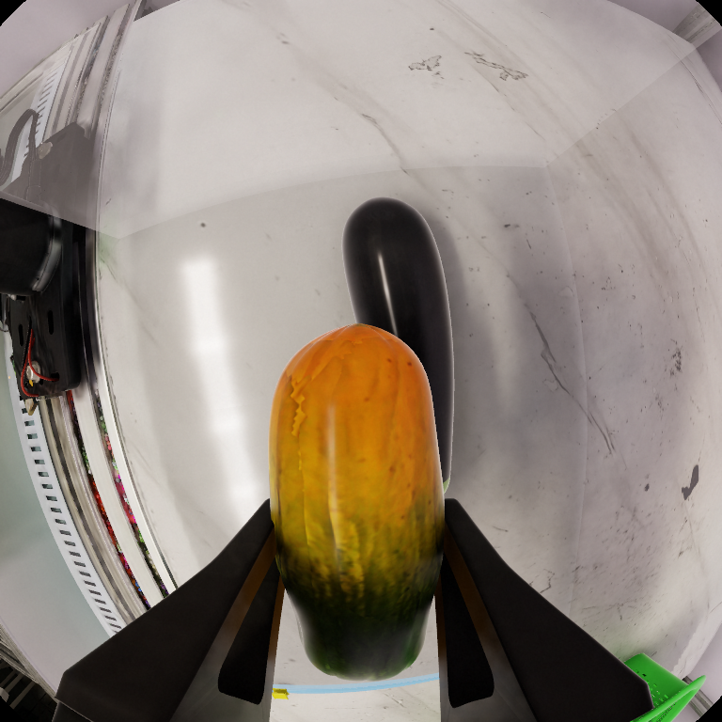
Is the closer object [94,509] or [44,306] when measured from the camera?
[44,306]

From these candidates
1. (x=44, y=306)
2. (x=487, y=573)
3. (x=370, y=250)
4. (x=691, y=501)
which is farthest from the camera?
(x=691, y=501)

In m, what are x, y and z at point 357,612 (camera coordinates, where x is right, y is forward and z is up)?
(-0.001, 0.067, -0.061)

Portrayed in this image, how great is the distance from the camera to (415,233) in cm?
12.6

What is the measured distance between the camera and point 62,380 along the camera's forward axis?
154 millimetres

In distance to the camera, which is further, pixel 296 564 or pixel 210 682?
pixel 296 564

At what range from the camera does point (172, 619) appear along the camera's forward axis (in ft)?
0.13

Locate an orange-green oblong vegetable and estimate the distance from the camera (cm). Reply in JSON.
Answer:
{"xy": [380, 568], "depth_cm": 6.6}

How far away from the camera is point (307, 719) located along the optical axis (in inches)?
7.86

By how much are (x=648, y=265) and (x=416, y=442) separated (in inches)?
9.01

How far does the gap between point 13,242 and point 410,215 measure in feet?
0.71

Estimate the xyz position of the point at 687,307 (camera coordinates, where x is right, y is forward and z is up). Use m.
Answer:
(0.251, 0.172, 0.041)

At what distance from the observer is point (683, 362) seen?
0.17 m

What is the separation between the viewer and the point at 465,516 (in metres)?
0.08

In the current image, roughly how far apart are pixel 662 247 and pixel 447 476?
228 millimetres

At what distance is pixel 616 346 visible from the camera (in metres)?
0.17

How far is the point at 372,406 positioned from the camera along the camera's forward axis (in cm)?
6.8

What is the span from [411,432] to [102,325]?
208 mm
